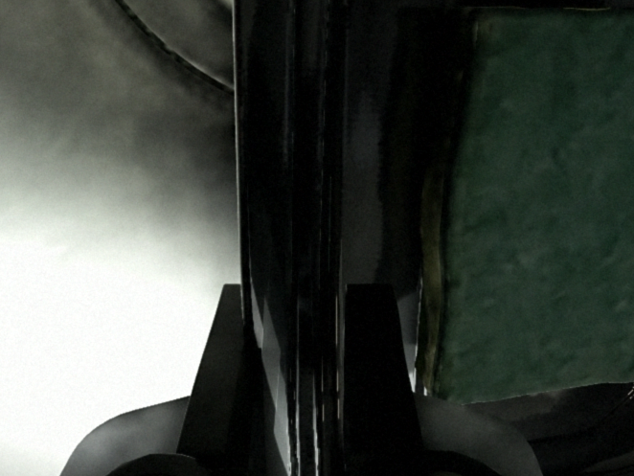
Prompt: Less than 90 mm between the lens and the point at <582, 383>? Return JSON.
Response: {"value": false}

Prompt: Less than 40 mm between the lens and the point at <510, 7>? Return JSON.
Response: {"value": false}

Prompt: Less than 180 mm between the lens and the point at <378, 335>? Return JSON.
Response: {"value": true}

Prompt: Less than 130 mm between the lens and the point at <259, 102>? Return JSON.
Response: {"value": true}

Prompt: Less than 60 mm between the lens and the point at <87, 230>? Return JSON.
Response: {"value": false}

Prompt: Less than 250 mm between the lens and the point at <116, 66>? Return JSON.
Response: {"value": true}

